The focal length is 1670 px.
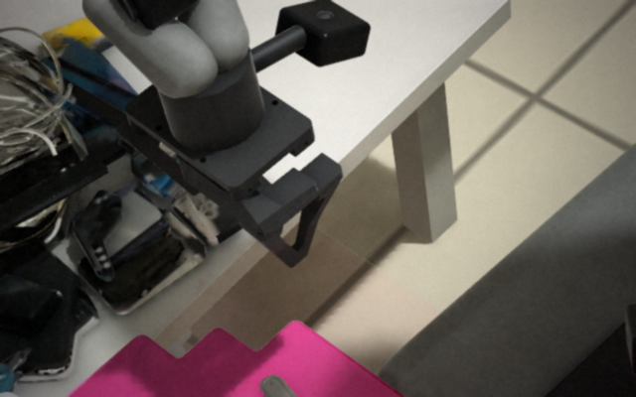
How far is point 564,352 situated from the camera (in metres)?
1.375

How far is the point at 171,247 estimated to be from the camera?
4.392 feet

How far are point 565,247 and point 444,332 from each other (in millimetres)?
136

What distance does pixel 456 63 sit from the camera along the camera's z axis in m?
1.468

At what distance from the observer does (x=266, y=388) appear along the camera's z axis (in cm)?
105.1

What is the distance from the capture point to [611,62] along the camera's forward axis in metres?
1.835

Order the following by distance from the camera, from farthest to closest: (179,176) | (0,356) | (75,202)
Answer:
(75,202), (0,356), (179,176)

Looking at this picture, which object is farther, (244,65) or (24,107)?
(24,107)

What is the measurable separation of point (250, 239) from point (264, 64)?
392 millimetres

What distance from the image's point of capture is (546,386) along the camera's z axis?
1.357m

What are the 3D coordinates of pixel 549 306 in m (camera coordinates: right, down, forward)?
(0.195, 0.091, 1.407)

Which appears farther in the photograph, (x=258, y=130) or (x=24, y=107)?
(x=24, y=107)

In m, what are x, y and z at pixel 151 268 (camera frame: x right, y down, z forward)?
(-0.133, 0.056, 1.328)

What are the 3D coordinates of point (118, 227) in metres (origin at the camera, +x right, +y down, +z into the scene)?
(-0.161, 0.024, 1.348)

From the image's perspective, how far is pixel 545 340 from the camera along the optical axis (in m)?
1.385

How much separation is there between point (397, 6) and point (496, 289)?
274 millimetres

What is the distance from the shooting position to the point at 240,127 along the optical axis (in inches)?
37.41

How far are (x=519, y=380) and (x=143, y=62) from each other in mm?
568

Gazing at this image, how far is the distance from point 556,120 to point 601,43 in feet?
0.412

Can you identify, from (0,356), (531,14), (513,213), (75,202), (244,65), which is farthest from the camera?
(531,14)

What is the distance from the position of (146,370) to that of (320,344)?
0.113m

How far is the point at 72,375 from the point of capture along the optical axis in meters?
1.283
